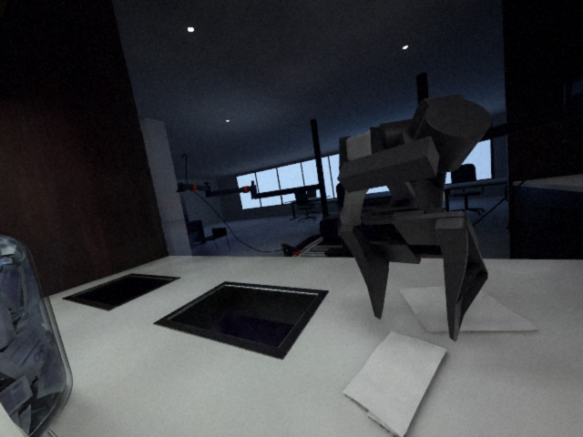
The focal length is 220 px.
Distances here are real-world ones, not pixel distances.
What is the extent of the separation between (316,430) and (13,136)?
1.041 m

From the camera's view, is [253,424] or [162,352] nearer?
[253,424]

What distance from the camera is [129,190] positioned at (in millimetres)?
889

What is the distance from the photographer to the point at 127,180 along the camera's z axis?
88.6 cm

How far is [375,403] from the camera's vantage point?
198 mm

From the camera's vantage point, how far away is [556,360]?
0.717 feet

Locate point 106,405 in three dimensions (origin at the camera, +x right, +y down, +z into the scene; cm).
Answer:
(-21.1, 21.3, 24.5)

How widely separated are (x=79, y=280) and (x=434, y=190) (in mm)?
1041

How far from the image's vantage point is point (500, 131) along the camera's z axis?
591mm

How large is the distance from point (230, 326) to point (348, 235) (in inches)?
22.05

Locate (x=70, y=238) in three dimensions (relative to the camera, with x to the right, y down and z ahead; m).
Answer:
(-0.741, 0.069, 0.724)

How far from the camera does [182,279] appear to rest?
648 millimetres

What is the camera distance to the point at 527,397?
0.619ft

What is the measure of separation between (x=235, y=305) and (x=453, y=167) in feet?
1.705

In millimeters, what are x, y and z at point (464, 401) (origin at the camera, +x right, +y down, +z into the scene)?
(154, 164, 193)

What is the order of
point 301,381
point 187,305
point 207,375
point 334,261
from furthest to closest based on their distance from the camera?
1. point 334,261
2. point 187,305
3. point 207,375
4. point 301,381

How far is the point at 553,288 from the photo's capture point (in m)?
0.335

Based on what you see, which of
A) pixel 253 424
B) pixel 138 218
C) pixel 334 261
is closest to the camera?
pixel 253 424

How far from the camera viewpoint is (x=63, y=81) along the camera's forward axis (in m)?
0.738

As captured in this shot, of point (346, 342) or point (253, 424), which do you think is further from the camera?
point (346, 342)

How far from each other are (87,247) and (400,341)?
987mm

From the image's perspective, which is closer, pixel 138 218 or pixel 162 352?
pixel 162 352

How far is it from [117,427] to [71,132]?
0.938 meters
